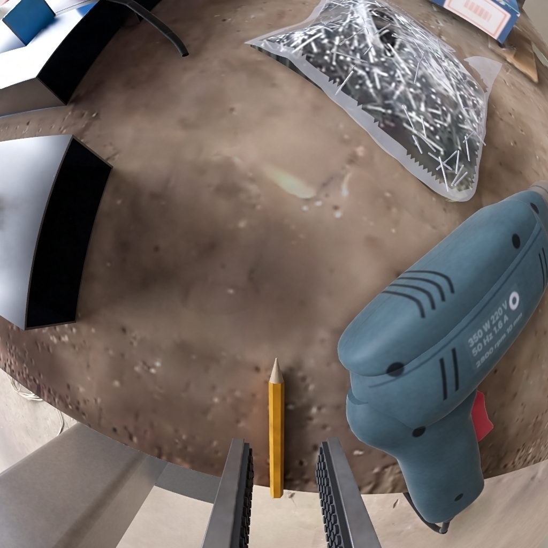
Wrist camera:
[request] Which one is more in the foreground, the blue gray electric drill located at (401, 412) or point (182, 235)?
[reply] the blue gray electric drill located at (401, 412)
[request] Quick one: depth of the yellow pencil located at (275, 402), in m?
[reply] 0.119 meters
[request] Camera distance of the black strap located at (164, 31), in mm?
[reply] 124 millimeters
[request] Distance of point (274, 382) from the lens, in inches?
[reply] 4.7 inches
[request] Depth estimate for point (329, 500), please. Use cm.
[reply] 6.0 centimeters
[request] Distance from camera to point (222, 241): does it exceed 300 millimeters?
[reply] no
